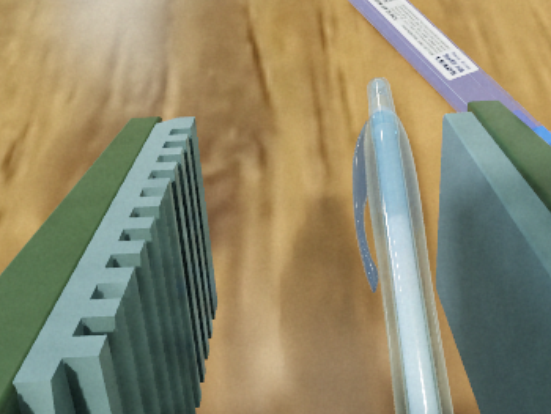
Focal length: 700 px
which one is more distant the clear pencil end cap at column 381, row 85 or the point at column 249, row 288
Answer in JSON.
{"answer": "clear pencil end cap at column 381, row 85"}
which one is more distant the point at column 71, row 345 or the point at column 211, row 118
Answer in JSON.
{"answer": "point at column 211, row 118"}
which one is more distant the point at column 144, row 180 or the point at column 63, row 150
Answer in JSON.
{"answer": "point at column 63, row 150"}
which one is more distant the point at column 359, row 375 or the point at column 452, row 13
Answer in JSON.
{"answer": "point at column 452, row 13"}
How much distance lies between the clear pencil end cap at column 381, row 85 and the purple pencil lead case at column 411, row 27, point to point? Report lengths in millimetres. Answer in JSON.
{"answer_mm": 27}
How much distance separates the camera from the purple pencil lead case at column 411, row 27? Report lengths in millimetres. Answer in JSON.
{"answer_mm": 176}
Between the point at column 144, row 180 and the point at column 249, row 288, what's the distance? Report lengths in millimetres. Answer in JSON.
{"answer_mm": 73}
